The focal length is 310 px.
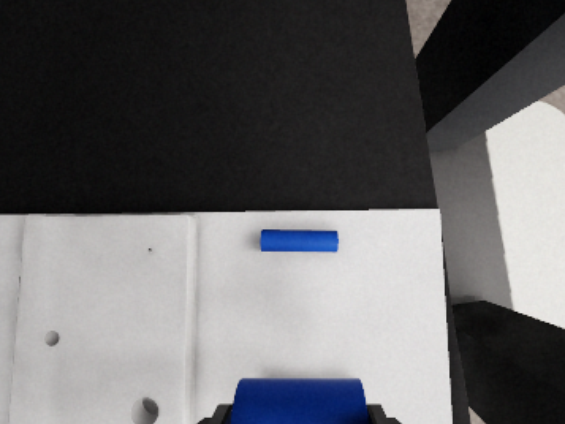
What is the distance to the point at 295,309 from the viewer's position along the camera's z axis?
0.204m

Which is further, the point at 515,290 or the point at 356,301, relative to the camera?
the point at 515,290

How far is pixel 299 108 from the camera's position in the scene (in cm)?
22.1

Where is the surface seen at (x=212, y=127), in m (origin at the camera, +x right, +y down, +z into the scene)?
(-0.047, -0.062, 0.226)

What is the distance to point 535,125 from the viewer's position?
0.690 meters

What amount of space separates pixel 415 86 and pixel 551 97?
1.183 m

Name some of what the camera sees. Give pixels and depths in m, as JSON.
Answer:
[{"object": "blue thin cylinder", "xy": [291, 236], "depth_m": 0.194}]

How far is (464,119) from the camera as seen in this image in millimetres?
488

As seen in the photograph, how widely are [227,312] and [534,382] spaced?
392 mm

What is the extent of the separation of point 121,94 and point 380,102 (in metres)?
0.191

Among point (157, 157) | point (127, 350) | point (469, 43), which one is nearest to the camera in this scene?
point (127, 350)

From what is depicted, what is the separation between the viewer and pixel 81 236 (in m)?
0.207

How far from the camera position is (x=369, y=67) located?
0.219m

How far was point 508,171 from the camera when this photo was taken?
2.256 feet

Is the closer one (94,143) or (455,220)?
(94,143)

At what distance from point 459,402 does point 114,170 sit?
0.286 metres

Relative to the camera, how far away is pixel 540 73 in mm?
346

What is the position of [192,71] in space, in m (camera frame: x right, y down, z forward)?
(-0.063, -0.104, 0.231)
